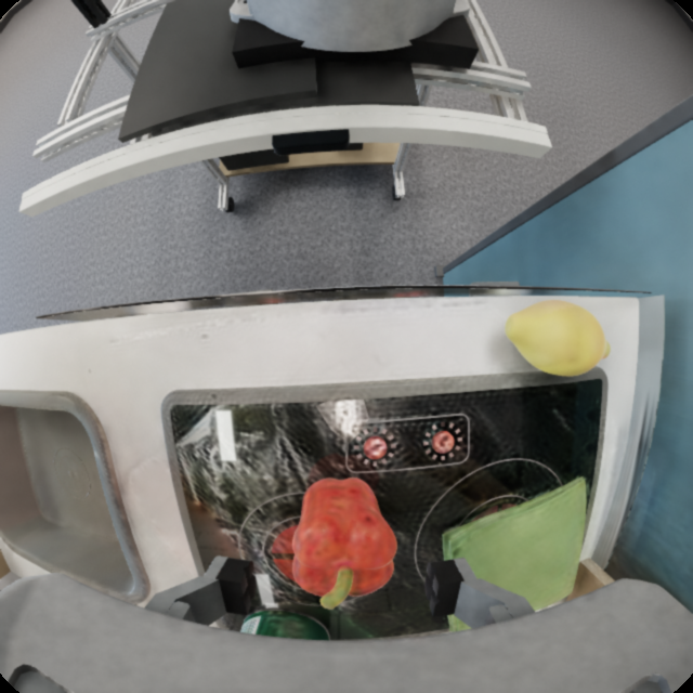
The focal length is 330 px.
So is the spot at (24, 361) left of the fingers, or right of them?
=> Left, that's it.
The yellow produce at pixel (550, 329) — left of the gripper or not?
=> no
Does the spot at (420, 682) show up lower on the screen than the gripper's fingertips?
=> Yes.
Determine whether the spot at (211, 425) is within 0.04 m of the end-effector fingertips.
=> no
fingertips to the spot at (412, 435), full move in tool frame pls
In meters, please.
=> Shift 0.037 m to the right, 0.045 m up and 0.057 m forward.
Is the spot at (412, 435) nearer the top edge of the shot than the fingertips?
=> Yes.
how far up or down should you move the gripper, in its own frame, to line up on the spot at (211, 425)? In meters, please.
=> You'd move 0.049 m up.
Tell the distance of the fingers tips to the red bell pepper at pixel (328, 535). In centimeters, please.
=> That's about 1.8 cm.
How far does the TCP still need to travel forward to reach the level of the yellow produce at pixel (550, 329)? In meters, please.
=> Roughly 0.025 m.
